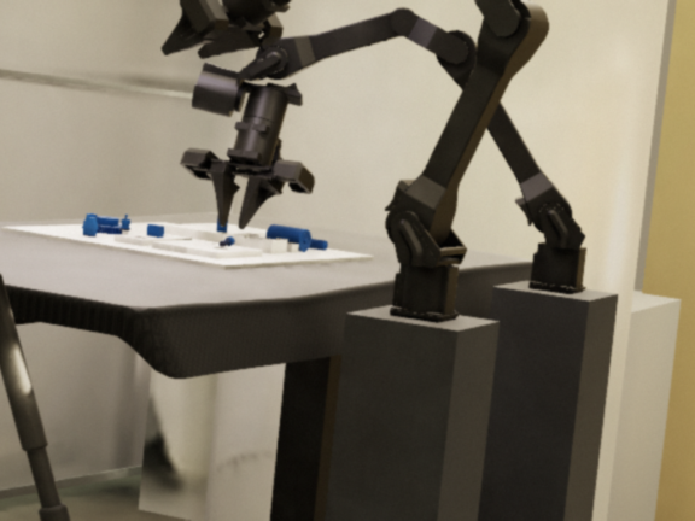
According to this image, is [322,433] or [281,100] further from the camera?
[322,433]

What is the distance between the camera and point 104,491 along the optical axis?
4599 mm

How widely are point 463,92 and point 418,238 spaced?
177 millimetres

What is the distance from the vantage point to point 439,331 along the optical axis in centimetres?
230.0

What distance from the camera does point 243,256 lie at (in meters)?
2.760

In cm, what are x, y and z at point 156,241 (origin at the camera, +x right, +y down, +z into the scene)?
(-26.2, -2.6, 276.4)

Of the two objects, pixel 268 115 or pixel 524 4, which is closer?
pixel 524 4

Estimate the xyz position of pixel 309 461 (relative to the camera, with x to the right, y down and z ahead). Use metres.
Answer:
(-0.062, 0.325, 3.265)

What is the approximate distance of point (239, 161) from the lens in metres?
2.839

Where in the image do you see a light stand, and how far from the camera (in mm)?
[36,433], 2141 mm

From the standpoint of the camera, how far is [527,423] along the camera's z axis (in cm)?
279.1

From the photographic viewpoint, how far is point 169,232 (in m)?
2.972

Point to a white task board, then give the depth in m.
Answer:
[200, 239], 2.943 m

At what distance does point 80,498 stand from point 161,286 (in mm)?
2194

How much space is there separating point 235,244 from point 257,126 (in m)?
0.180

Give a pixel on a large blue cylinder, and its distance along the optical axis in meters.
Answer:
(301, 236), 2.908 meters

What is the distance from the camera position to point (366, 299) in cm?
264.8

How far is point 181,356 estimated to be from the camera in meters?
2.200

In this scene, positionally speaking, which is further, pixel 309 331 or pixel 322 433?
pixel 322 433

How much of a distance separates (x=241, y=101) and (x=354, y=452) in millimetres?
692
